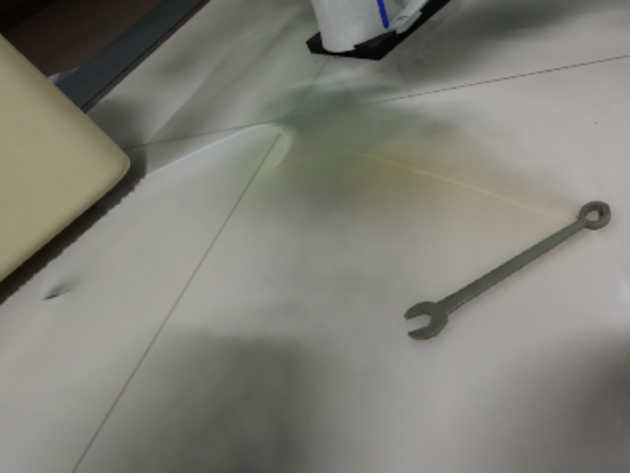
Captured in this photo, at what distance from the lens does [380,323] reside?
277mm

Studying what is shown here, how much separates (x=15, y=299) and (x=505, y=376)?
22.96 inches

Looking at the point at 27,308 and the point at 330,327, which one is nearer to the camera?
the point at 330,327

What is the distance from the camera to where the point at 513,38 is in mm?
455

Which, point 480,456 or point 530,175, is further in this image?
point 530,175

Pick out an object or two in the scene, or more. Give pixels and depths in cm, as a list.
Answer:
- grey combination wrench (457,297): 25.0 cm

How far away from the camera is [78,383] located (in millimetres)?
402

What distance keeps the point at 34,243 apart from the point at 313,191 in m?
0.35

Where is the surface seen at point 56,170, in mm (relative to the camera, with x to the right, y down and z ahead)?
(-280, -68, 571)

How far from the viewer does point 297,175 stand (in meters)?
0.47

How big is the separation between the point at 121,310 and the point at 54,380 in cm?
7.9

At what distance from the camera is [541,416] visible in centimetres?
17.7

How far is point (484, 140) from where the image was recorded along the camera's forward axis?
14.00 inches

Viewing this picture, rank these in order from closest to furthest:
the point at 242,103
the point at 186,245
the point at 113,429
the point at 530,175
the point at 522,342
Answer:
the point at 522,342
the point at 530,175
the point at 113,429
the point at 186,245
the point at 242,103

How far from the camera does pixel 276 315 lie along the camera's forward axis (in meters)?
0.34

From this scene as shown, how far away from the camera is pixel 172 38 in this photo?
119.7 centimetres

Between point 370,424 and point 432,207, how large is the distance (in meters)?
0.19

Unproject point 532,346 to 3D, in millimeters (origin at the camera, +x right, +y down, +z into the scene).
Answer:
(137, 69, 205)
